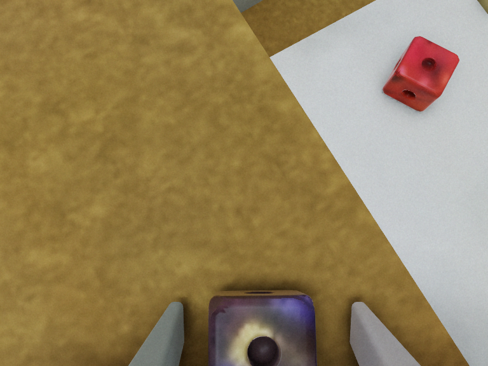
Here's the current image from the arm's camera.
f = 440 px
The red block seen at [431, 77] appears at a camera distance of 11 inches.
